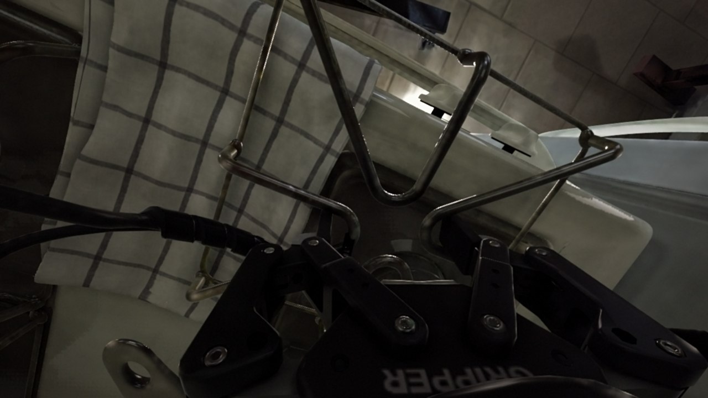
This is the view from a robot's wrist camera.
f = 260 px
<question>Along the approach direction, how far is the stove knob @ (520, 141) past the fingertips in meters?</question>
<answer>0.094 m</answer>
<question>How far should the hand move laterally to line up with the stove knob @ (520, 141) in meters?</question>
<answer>0.149 m to the right</answer>
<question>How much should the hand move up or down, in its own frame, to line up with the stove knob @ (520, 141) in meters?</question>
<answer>0.034 m up</answer>
